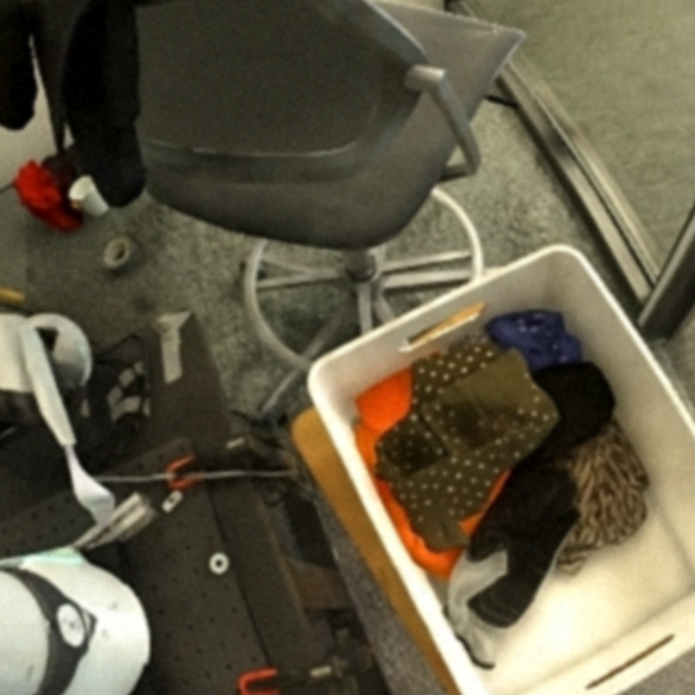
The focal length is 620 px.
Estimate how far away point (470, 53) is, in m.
0.770
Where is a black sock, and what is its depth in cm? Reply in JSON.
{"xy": [479, 581], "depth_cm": 58.7}
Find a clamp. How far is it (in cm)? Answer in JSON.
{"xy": [330, 665], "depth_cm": 52.0}
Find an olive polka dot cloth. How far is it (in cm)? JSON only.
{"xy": [423, 449], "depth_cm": 57.6}
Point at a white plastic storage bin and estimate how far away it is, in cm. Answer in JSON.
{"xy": [535, 678], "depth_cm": 61.9}
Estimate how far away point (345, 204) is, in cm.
72.8
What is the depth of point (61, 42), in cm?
32.4
